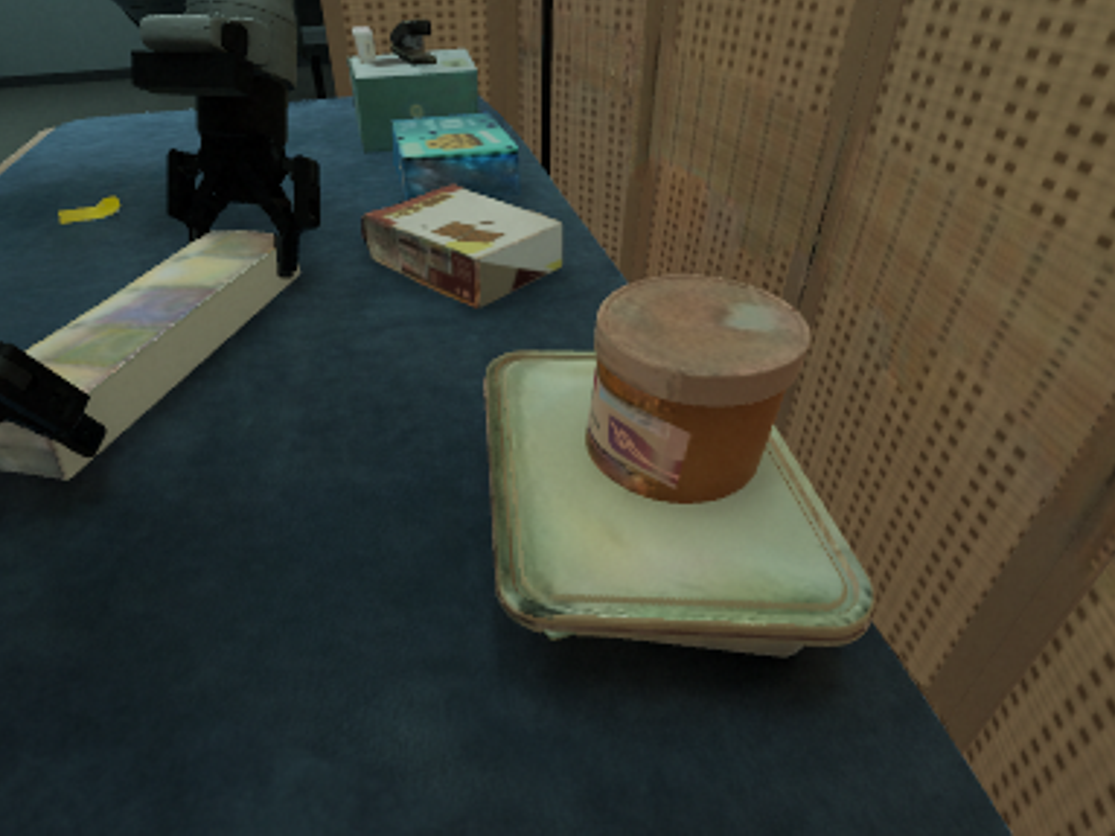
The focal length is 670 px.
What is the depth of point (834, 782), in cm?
26.4
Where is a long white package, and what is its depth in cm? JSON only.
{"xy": [164, 310], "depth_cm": 49.9}
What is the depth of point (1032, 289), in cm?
51.9
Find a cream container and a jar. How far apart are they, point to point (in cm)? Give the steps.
Cream container: at (781, 648), depth ≈ 29.7 cm
Jar: at (641, 452), depth ≈ 30.1 cm
Gap in the image plane ≈ 10.6 cm
Depth gap = 30.1 - 29.7 = 0.4 cm
Straight-line distance = √(gap in the image plane² + depth gap²) = √(10.6² + 0.4²) = 10.6 cm
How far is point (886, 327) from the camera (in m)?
0.69
